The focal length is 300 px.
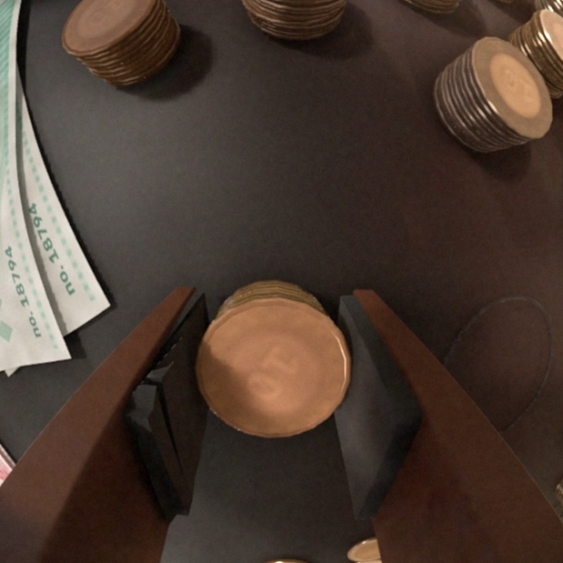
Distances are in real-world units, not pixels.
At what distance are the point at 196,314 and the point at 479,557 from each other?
2.08 inches

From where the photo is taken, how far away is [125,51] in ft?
0.162

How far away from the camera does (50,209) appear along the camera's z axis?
0.225ft

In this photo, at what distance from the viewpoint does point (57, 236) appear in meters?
0.070

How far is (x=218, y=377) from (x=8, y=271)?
0.268 ft

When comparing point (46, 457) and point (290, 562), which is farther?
point (290, 562)

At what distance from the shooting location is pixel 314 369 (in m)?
0.048

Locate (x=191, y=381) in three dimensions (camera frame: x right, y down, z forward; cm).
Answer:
(-1.5, 1.7, 4.7)

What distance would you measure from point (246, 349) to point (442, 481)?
0.113 ft

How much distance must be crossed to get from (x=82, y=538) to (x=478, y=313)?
10.0 cm

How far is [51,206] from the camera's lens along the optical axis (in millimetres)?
69

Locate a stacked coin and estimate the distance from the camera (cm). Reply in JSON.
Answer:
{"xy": [247, 375], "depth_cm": 4.8}

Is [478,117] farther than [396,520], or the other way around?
[478,117]

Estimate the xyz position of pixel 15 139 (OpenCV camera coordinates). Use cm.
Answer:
(-8.7, -4.9, 6.4)

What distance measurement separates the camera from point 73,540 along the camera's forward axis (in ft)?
0.045

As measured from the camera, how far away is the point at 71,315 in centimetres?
7.3

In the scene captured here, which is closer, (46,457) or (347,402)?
(46,457)

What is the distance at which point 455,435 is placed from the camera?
2.4 centimetres
